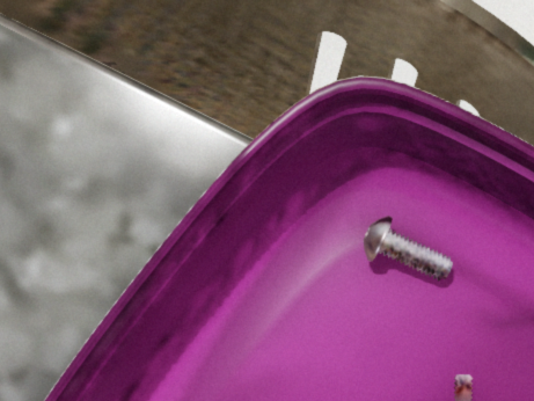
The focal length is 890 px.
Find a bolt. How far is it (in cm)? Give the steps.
Position in the image: (443, 265)
Edges: (365, 234), (450, 259)
Apparent span = √((450 − 365)² + (259 − 234)²) = 89 px
Actual span ≈ 1.9 cm
Depth = focal length × actual span / apparent span = 890 × 1.9 / 89 = 19.0 cm
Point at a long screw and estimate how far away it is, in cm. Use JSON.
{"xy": [462, 400], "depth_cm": 18.8}
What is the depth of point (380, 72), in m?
0.31
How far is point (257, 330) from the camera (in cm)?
19.4
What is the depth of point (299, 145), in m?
0.18
